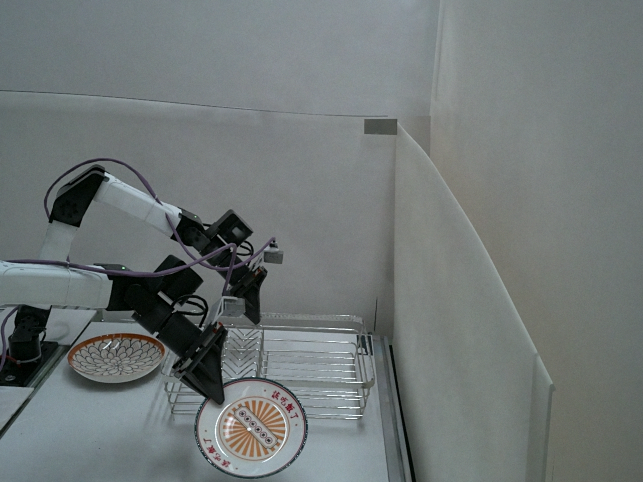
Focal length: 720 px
> Please compare the point at column 65, row 355 and the patterned plate near column 244, row 438 and say which is nearer to the camera.
(A) the patterned plate near column 244, row 438 (B) the point at column 65, row 355
(A)
> Please compare the point at column 317, row 433 and the point at column 194, row 372 and say which is nearer to the camera.
(A) the point at column 317, row 433 (B) the point at column 194, row 372
(B)
> Distance of the silver wire dish rack near column 286, row 382 from the lens?
(A) 2.8 m (B) 0.3 m (C) 0.6 m (D) 1.3 m
(D)
> Estimate how far the patterned plate near column 244, row 438 lies from the point at column 170, row 292 in the physical scene.
(A) 0.1 m (B) 0.3 m (C) 0.5 m
(B)
> What's the z-distance of the point at column 163, row 333 from the camera?
(A) 1.2 m (B) 0.1 m (C) 0.3 m (D) 0.6 m
(A)
> Looking at this photo, what's the depth of the point at column 251, row 393?
(A) 1.8 m (B) 1.2 m (C) 2.8 m
(B)
> What's the depth to the point at column 132, row 453?
(A) 2.7 m (B) 0.6 m (C) 1.3 m
(C)
> Say how far the silver wire dish rack near column 286, row 382 is from the point at column 132, row 453.
(A) 1.1 m (B) 0.3 m (C) 0.6 m (D) 2.0 m
(B)
